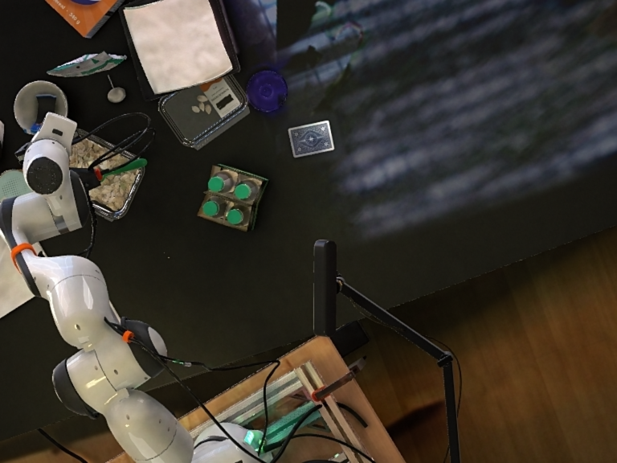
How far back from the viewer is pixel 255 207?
14.160 ft

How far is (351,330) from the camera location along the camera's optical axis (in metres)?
4.989

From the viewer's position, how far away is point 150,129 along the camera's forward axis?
4.130m

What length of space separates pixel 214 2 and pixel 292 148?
0.345m

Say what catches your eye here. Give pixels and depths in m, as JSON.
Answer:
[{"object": "single playing card", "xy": [300, 138], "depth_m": 4.346}, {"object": "bowl", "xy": [30, 100], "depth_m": 4.391}, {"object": "clear package", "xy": [226, 94], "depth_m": 4.354}, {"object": "blue disc", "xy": [271, 94], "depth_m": 4.340}]

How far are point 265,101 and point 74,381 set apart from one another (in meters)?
0.855

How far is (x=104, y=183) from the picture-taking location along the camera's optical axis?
14.345 feet

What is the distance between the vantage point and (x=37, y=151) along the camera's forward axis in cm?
397.6

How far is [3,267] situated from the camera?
14.540 ft

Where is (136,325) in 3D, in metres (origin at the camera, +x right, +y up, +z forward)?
(-0.315, -0.173, 3.783)

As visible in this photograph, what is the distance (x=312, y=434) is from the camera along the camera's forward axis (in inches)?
167.79

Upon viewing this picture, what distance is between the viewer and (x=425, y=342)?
378.7 cm

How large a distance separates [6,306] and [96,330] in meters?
0.715

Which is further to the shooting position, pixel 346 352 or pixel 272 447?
pixel 346 352

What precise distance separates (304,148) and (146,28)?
1.358 feet

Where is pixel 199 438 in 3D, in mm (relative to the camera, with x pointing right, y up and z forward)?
(-226, -430, 4296)

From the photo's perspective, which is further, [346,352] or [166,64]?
[346,352]

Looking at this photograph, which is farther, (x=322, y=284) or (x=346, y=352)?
(x=346, y=352)
